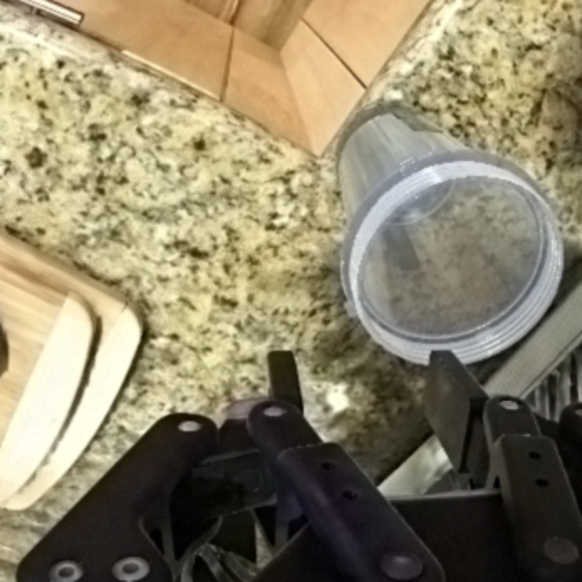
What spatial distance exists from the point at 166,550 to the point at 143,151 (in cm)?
30.7

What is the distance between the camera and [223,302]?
0.430 meters

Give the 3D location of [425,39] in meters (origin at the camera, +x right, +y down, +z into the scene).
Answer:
(0.086, -0.160, 0.335)

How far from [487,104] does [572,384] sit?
20.2 centimetres

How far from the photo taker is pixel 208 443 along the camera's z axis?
0.112m

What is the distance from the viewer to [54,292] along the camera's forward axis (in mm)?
378

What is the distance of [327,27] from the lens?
73.5 centimetres

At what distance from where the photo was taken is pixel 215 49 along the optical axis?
699 mm

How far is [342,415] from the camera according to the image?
0.504m

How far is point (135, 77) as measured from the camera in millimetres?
337

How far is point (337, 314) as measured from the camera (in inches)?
17.44

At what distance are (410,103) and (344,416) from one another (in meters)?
0.279

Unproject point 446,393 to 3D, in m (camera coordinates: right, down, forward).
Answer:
(0.043, 0.027, 0.153)
